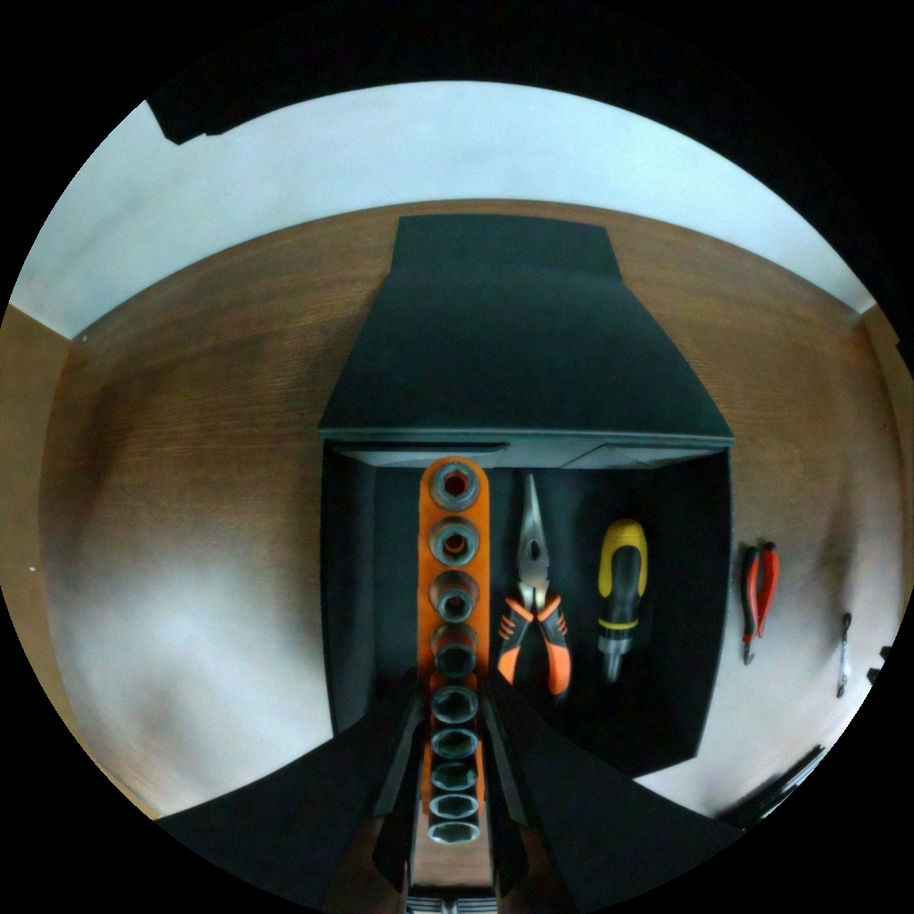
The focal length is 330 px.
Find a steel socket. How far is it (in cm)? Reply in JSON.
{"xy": [469, 492], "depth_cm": 6.5}
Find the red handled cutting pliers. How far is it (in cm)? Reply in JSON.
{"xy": [758, 618], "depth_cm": 16.9}
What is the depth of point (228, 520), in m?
0.204
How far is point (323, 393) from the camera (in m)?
0.220
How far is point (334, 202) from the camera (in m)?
0.244
